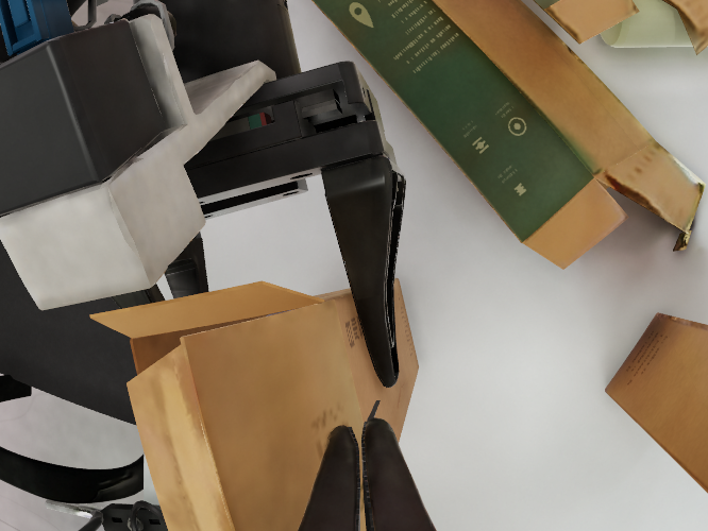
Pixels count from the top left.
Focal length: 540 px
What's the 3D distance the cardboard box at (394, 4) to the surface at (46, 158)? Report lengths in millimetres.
263 millimetres
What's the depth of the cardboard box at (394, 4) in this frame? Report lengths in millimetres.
291 millimetres
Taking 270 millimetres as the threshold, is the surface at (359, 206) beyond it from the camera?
no
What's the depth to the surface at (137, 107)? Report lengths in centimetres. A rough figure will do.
9 centimetres
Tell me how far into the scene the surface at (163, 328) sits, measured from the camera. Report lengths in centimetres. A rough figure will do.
14 centimetres
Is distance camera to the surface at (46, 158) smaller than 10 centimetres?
yes
